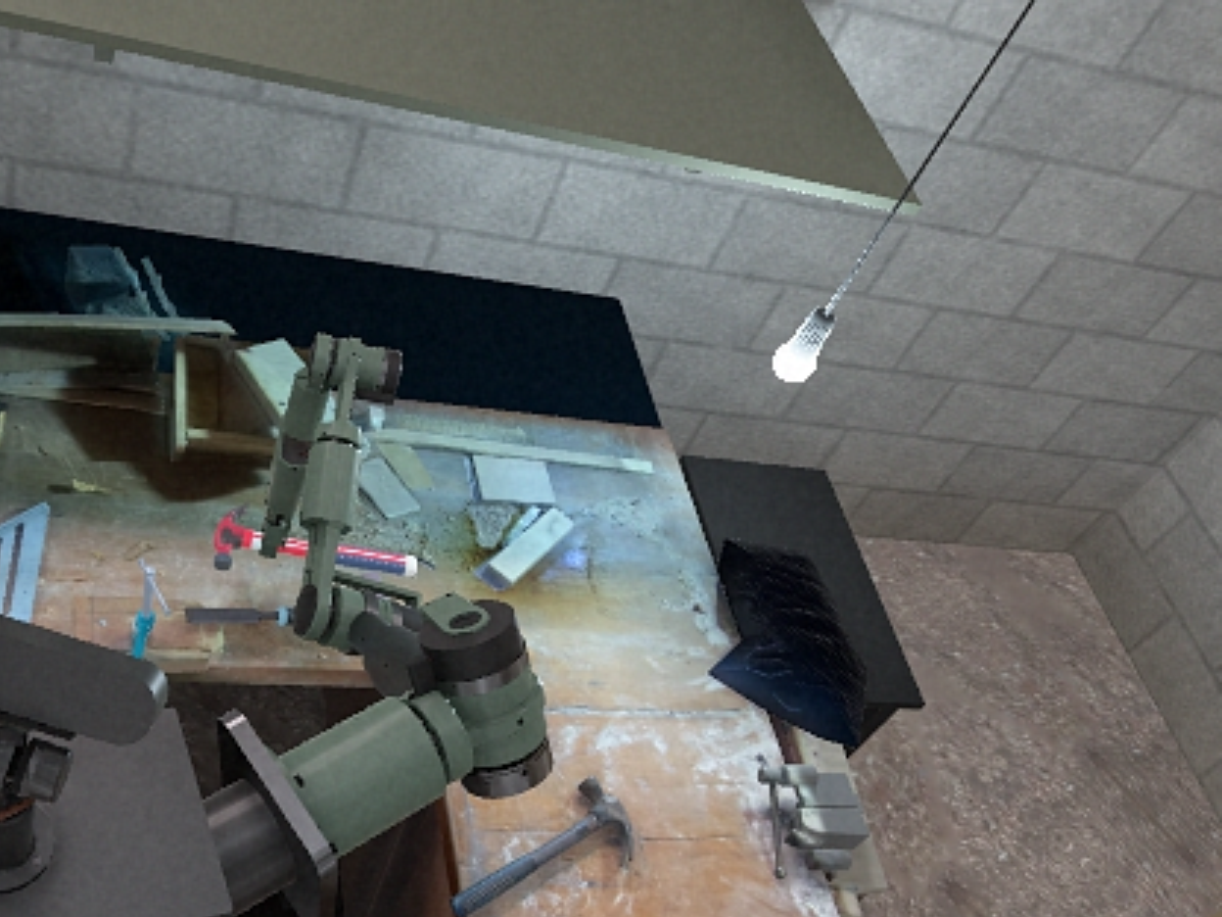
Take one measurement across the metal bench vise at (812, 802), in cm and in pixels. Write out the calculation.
True size: about 15.0 cm
Edge pixels: (807, 764), (823, 869)
Size in the image = sqrt((823 - 807)^2 + (869 - 764)^2) = 106 px
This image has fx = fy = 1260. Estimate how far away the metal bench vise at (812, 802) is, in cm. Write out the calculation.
Depth = focal length * true size / size in the image = 1260 * 15.0 / 106 = 178.3 cm
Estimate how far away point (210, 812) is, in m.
0.951
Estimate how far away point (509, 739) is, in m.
1.048
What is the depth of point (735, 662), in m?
1.986
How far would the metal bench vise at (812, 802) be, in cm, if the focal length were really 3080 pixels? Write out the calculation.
Depth = focal length * true size / size in the image = 3080 * 15.0 / 106 = 435.8 cm
